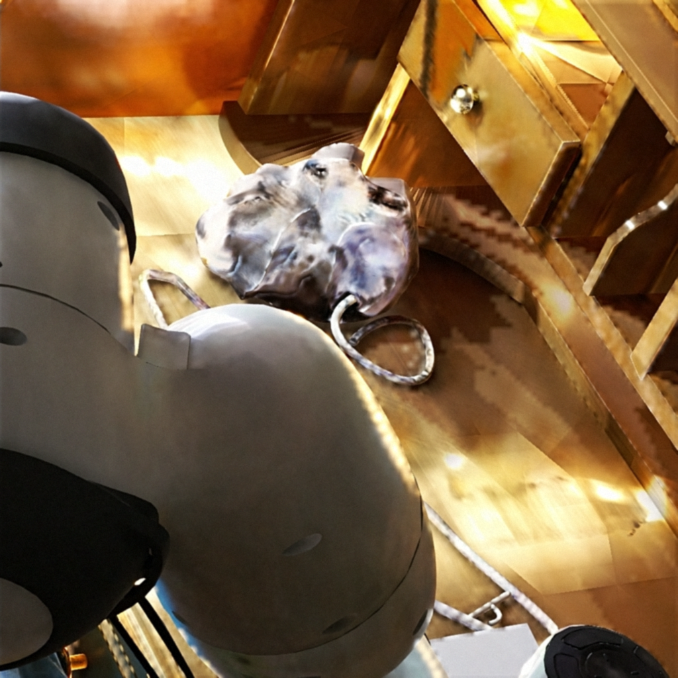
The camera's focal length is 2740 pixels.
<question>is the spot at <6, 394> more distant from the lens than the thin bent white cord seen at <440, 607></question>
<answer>No</answer>
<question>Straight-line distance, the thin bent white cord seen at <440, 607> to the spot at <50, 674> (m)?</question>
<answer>Approximately 0.32 m.</answer>
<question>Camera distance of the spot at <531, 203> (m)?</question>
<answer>About 2.00 m from the camera.</answer>
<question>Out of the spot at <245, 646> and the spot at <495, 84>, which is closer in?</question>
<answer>The spot at <245, 646>, by the look of it.</answer>
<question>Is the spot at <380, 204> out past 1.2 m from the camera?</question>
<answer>Yes</answer>
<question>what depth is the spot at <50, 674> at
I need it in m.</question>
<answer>The camera is 1.71 m from the spot at <50, 674>.</answer>
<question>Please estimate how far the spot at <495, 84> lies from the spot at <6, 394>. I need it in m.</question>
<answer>About 1.15 m apart.</answer>
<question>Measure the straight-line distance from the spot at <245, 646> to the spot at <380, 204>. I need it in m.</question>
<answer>I'd say 1.08 m.</answer>
